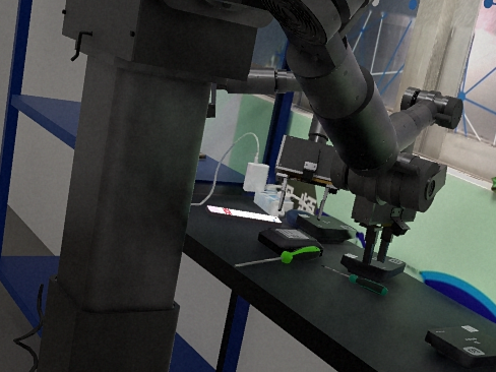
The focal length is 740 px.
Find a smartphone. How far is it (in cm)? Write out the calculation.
Position in the image: (263, 219)
Opposite edges: (206, 210), (281, 222)
Span in pixels = √((281 − 206)² + (222 − 210)²) = 76 px
Physical span ≈ 17.6 cm
Depth = focal length × physical span ÷ span in pixels = 740 × 17.6 ÷ 76 = 171.4 cm
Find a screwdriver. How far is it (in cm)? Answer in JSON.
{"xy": [302, 256], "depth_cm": 149.8}
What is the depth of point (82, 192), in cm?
107.3
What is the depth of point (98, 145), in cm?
103.3
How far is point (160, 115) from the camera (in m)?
1.032
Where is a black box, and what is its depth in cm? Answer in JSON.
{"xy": [294, 241], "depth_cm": 153.7}
